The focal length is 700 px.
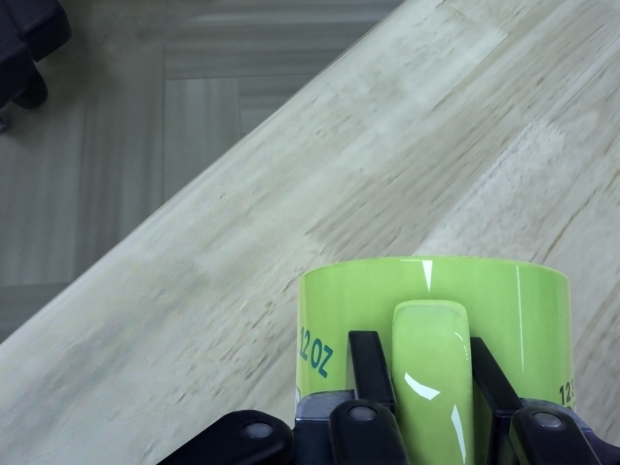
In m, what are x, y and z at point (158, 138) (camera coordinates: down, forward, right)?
(-0.170, 1.269, -0.276)

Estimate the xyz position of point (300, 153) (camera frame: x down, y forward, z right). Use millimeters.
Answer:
(-46, 405, -6)

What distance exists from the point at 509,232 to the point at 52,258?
3.012 feet

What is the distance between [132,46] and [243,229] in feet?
3.661

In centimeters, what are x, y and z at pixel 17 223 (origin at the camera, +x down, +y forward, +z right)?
(-1.5, 116.3, -48.9)

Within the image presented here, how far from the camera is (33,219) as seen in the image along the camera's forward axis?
1.169 metres

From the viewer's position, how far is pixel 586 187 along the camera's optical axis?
403 millimetres

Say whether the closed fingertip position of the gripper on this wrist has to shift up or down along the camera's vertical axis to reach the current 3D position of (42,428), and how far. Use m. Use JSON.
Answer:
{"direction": "down", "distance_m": 0.055}

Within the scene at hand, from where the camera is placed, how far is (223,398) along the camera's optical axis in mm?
329

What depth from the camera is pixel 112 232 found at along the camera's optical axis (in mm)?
1165

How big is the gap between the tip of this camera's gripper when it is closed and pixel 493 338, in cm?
2.6

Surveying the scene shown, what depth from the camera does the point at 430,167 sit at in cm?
40.5

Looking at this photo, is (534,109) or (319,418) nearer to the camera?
(319,418)

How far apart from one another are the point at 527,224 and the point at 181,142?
0.962m

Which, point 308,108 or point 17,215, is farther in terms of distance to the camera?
point 17,215

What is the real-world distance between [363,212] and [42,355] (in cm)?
18.0

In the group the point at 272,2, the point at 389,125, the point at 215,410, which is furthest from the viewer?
the point at 272,2

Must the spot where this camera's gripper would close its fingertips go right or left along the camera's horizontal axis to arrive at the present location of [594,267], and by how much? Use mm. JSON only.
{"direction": "right", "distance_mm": 128}

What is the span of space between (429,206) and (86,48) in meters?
1.161

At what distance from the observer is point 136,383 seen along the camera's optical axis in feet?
1.083

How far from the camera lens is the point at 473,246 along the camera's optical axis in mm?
378

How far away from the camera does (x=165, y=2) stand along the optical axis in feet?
4.765

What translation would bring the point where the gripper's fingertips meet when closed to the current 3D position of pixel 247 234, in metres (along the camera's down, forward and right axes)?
(-0.033, 0.205, -0.058)

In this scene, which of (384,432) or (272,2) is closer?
(384,432)

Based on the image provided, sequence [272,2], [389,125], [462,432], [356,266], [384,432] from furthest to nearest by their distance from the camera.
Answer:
[272,2]
[389,125]
[356,266]
[462,432]
[384,432]

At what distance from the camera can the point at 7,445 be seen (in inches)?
12.31

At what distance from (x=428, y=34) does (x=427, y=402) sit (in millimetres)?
364
